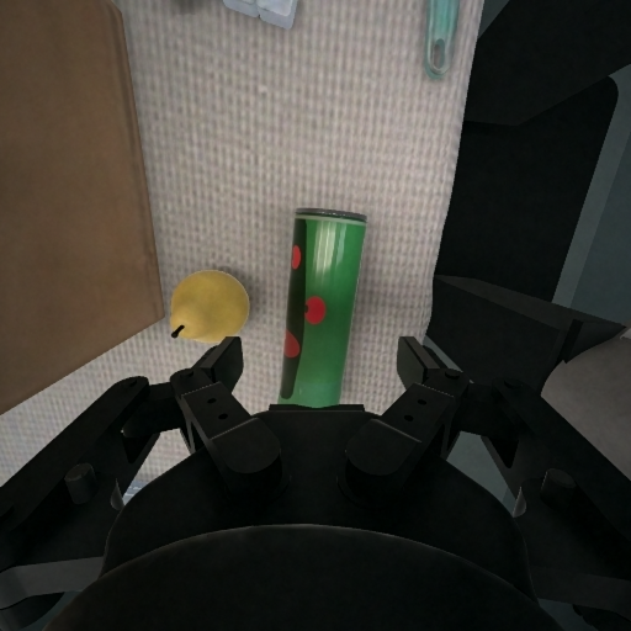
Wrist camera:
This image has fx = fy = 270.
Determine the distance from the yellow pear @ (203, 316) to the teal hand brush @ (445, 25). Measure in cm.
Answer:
It comes to 31.6cm.
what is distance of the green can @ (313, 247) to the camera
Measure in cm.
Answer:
Looks like 22.7cm.
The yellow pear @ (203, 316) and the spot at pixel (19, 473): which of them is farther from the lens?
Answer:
The yellow pear @ (203, 316) is the farther one.
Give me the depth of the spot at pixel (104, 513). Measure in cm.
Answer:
The spot at pixel (104, 513) sits about 6.2cm away.
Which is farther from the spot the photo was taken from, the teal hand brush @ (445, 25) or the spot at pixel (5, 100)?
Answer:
The teal hand brush @ (445, 25) is the more distant one.
